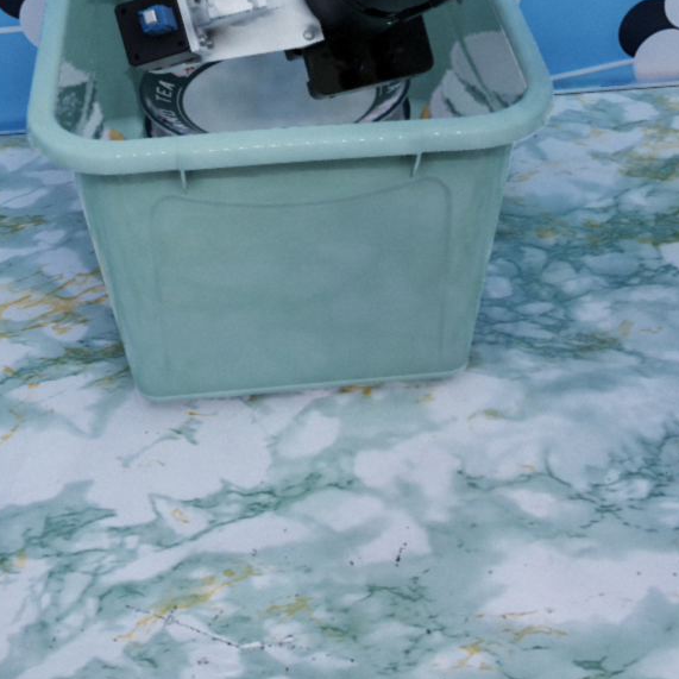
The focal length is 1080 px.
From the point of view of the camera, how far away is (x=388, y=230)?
0.551m

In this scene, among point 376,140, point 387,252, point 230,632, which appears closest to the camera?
point 376,140

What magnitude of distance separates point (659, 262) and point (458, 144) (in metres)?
0.281

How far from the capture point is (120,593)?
0.541 meters

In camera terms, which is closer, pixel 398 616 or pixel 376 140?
pixel 376 140

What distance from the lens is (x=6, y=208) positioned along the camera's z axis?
0.768 metres

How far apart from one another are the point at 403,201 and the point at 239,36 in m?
0.114

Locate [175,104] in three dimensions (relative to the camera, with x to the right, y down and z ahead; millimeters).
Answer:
(-110, -158, 717)

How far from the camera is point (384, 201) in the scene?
1.759ft

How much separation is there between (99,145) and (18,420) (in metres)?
0.209

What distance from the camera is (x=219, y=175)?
510 millimetres

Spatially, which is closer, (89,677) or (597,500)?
(89,677)

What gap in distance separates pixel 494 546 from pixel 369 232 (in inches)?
6.84

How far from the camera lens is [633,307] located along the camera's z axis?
2.268ft

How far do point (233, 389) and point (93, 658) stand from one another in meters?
0.174

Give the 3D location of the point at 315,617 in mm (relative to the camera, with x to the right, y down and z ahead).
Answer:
(-12, 135, 531)

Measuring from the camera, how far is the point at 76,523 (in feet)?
1.874

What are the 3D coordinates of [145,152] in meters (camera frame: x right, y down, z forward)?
(-0.087, -0.084, 0.481)

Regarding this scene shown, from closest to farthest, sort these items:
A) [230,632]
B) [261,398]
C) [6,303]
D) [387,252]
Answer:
1. [230,632]
2. [387,252]
3. [261,398]
4. [6,303]

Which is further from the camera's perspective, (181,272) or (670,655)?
(181,272)

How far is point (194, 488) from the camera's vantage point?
0.588 m

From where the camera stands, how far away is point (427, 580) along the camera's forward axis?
0.546 meters

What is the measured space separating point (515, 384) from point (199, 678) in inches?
9.96
